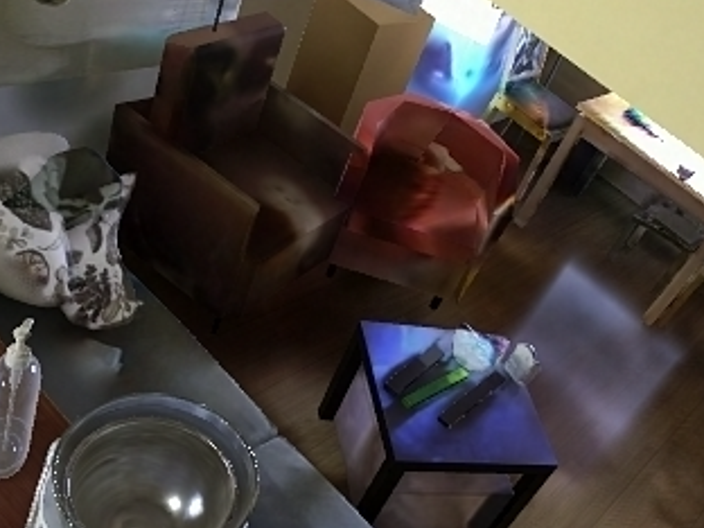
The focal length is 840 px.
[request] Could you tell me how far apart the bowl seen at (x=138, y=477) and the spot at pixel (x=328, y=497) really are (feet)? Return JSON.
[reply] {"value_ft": 3.5}
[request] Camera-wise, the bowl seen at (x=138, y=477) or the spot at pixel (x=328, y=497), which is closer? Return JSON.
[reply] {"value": "bowl seen at (x=138, y=477)"}
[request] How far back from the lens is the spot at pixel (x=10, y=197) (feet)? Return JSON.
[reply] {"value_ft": 7.6}
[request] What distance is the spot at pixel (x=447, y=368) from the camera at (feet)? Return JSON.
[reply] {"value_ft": 8.9}
